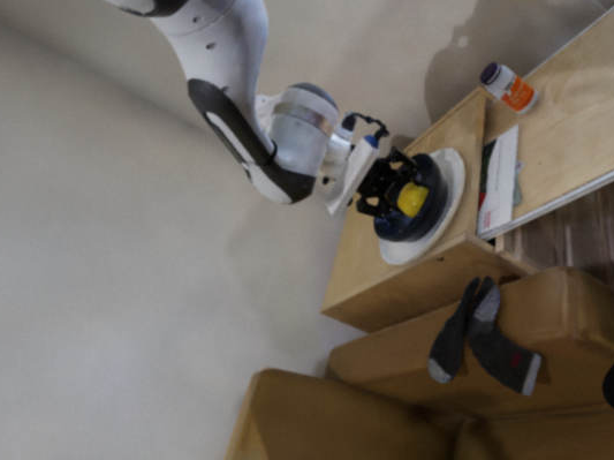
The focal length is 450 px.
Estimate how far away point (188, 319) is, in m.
1.171
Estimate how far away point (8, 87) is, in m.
1.157
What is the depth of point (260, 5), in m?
0.474
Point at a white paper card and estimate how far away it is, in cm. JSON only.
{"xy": [494, 217], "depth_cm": 76.2}
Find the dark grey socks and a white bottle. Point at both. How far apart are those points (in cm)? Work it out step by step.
Dark grey socks: at (506, 362), depth ≈ 62.0 cm
White bottle: at (517, 89), depth ≈ 79.8 cm
Difference in the image plane ≈ 43.9 cm
Depth difference = 79.8 − 62.0 = 17.8 cm
Total distance = √(difference in the image plane² + depth difference²) = √(43.9² + 17.8²) = 47.4 cm
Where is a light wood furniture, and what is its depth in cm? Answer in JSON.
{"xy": [594, 123], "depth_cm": 66.4}
